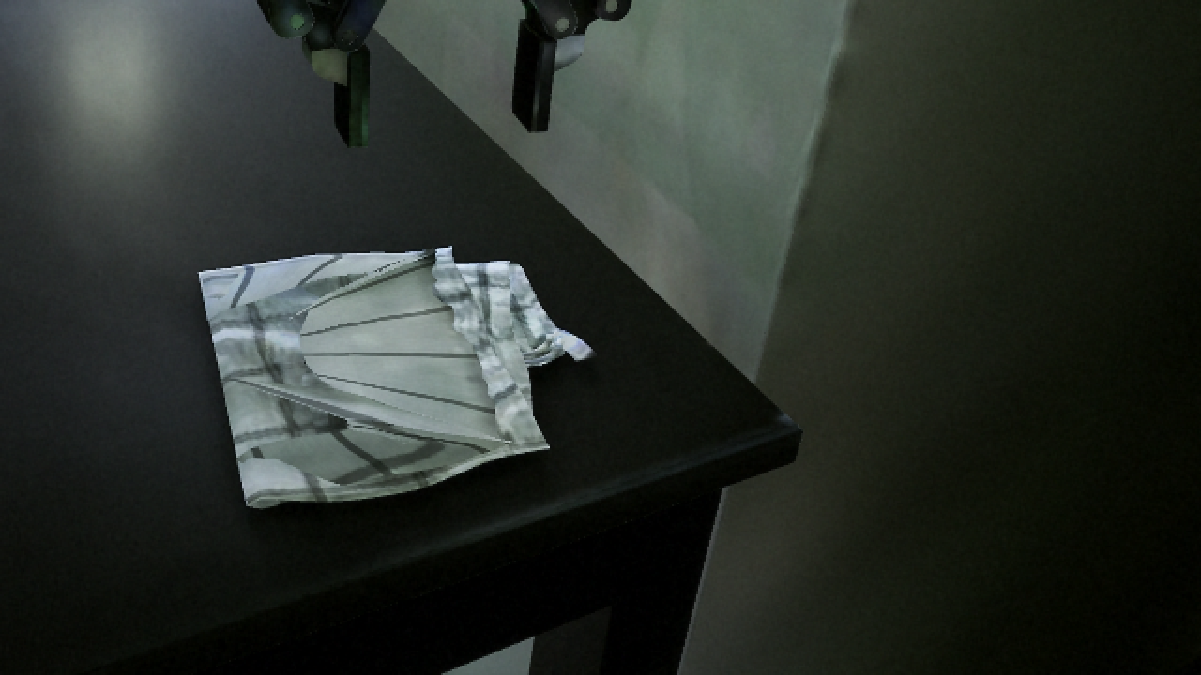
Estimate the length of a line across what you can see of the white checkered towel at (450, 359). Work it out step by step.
Physical size ≈ 14.8 cm
Opposite edges: (225, 393), (581, 340)
Size in pixels = √((581 - 225)² + (393 - 340)²) = 360 px
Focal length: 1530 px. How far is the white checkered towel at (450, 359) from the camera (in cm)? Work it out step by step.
Depth = focal length · physical size / size in pixels = 1530 · 14.8 / 360 = 62.9 cm
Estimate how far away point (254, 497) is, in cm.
53.9
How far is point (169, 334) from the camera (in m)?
0.617
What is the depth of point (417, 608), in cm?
58.2
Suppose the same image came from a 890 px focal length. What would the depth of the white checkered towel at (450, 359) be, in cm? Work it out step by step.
Depth = focal length · physical size / size in pixels = 890 · 14.8 / 360 = 36.6 cm
